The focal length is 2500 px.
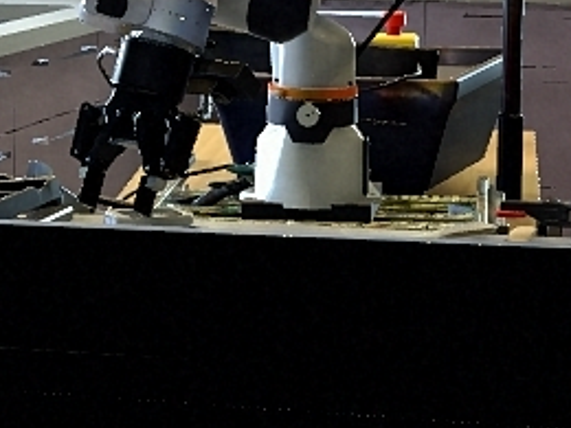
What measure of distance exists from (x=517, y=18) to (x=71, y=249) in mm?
1542

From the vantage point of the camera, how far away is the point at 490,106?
3717 mm

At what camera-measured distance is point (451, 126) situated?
3.497 m

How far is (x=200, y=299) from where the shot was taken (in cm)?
201.4

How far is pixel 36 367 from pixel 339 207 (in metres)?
1.245

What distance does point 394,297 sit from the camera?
1975 mm

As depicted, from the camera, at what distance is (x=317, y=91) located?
10.644 feet

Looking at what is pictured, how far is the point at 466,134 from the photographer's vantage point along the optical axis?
361.6cm

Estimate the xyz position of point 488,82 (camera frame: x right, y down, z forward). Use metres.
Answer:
(0.293, -0.190, 3.615)

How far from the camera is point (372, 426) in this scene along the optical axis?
79.04 inches

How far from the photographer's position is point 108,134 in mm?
2491

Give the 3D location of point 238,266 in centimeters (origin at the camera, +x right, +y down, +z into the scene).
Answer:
(-3.8, 4.2, 200.2)

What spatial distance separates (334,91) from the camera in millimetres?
3251

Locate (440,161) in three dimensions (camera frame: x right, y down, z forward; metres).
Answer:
(0.217, -0.074, 3.515)
